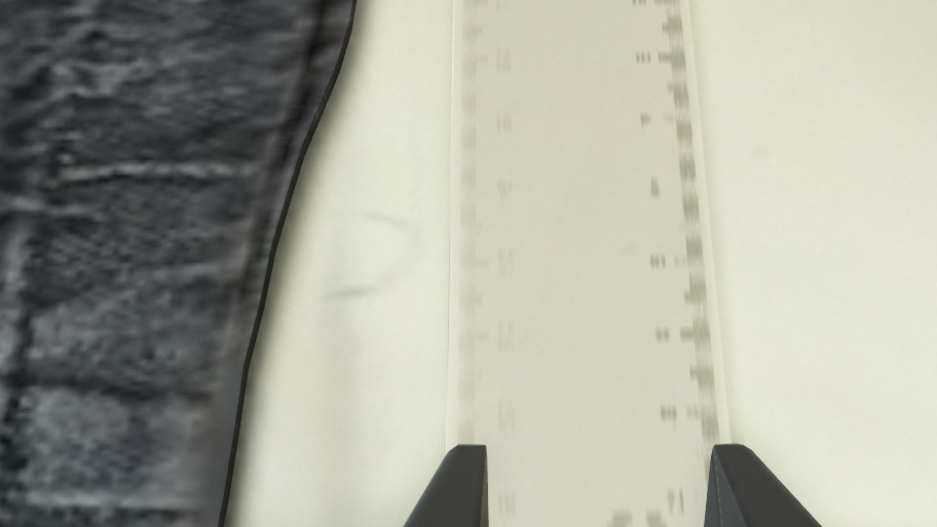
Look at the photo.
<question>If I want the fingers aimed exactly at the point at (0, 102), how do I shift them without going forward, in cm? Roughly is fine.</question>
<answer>left by 8, then up by 1</answer>
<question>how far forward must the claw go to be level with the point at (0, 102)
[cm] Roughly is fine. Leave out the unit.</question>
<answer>6</answer>
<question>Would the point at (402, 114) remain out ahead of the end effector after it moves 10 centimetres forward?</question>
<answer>No</answer>
